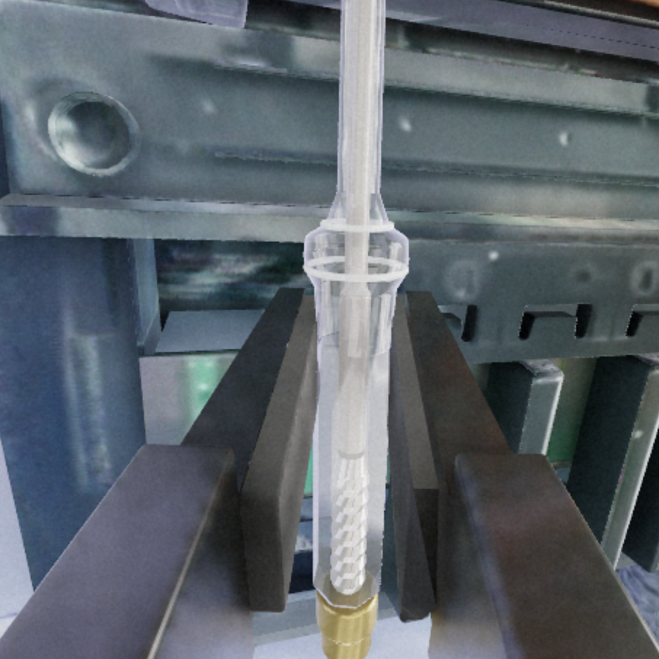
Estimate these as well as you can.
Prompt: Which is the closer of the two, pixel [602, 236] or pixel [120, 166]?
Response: Pixel [120, 166]

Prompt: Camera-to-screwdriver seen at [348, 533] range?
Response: 7.2 cm

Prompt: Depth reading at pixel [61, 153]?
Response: 10.8 cm

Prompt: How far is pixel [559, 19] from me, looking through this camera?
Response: 15.7 cm

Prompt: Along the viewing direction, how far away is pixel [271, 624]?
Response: 17.8 cm

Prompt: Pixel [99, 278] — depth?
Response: 13.8 cm

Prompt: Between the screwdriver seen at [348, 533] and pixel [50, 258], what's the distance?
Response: 11.3 cm

